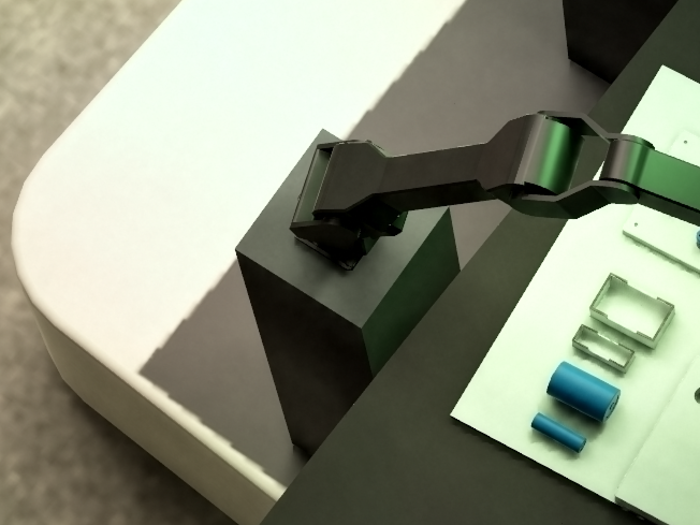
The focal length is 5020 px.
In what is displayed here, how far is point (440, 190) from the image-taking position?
4.308 metres

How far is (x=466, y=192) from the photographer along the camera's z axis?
4293mm

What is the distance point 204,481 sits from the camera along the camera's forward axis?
206.62 inches

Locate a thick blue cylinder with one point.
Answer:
(584, 383)

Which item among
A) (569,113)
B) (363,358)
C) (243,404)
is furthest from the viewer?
(243,404)

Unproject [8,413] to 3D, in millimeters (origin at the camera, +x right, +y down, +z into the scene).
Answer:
(-370, 164, 5424)

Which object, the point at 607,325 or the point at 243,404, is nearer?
the point at 607,325

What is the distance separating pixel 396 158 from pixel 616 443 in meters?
0.325

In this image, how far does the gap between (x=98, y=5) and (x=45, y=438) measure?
50.7cm

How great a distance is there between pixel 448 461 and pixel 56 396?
105.4 centimetres

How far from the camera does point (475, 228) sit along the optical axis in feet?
16.856

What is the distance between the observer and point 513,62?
5197 millimetres

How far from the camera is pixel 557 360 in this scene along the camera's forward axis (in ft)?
14.671

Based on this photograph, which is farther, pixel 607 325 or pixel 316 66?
pixel 316 66

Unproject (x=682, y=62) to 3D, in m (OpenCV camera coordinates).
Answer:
(0.302, -0.181, 4.567)

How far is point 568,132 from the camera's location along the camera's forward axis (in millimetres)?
4210

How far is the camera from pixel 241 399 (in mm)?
5094

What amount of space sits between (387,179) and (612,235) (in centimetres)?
25.1
